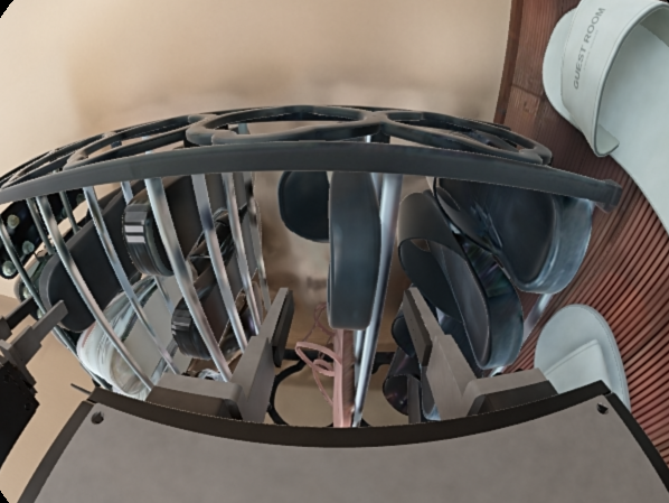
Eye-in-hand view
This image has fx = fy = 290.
> how far away is the black slide @ (x=309, y=201) from the camera in this shot
Roughly 31.6 cm.
> What is the distance between the camera and the black sandal @ (x=139, y=212)?
Roughly 15.4 cm.
> Checking: how far is pixel (x=247, y=399) from my camera right now?
Roughly 7.4 cm.
> The metal shoe rack @ (x=223, y=155) is how far from the camera?
Roughly 12.9 cm.
